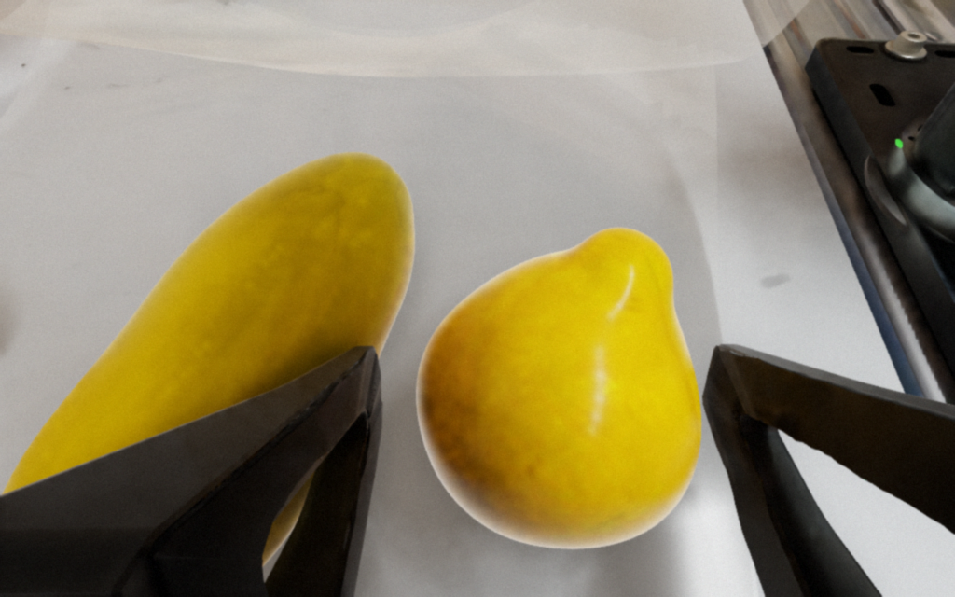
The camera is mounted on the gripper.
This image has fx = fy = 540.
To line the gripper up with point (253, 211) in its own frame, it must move 0.03m up.
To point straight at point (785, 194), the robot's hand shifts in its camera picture up.
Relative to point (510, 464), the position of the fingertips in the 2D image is higher.
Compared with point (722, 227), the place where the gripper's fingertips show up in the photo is lower.
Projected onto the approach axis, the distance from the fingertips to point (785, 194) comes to 0.09m.
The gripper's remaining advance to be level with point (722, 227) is 0.07m.
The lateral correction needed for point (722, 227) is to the right.
